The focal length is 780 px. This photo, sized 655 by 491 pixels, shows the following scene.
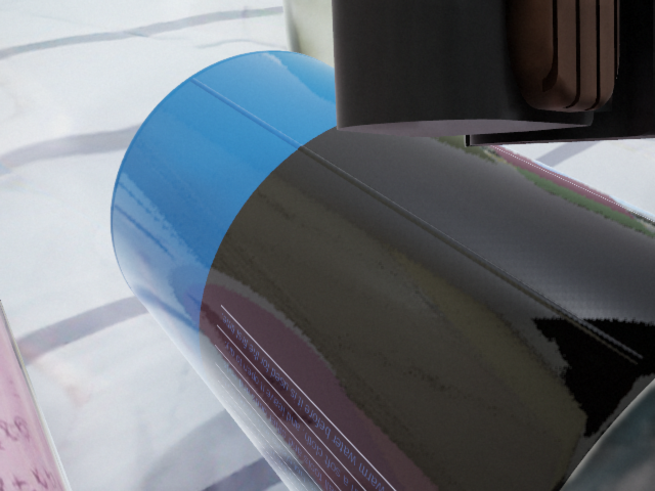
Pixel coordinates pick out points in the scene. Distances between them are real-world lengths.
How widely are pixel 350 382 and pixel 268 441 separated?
0.080 feet

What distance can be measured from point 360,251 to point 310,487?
3.2cm

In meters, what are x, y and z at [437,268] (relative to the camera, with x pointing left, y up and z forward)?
(-0.013, -0.003, 0.095)

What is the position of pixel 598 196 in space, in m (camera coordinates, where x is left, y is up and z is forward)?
(-0.036, 0.006, 0.104)

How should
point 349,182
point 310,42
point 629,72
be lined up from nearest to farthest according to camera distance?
1. point 629,72
2. point 349,182
3. point 310,42

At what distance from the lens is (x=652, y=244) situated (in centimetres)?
9.1

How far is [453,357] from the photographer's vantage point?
0.285ft

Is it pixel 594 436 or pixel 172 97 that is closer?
pixel 594 436

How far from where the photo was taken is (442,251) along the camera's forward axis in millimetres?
96

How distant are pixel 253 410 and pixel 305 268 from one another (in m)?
0.02

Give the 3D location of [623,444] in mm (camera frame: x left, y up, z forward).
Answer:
(-28, -19, 74)

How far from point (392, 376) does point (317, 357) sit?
0.01m

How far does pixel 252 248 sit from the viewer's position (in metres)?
0.12

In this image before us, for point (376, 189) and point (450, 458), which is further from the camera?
point (376, 189)

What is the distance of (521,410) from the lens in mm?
79

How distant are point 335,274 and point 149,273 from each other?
5.2 cm

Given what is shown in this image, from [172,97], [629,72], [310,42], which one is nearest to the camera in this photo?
[629,72]

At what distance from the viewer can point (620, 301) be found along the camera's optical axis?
0.08 meters

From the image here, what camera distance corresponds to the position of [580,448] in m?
0.07

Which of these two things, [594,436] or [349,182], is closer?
[594,436]

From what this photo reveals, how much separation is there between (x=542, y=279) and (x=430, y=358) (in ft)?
0.05

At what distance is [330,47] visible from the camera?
0.827 ft

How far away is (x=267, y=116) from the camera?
0.13 m
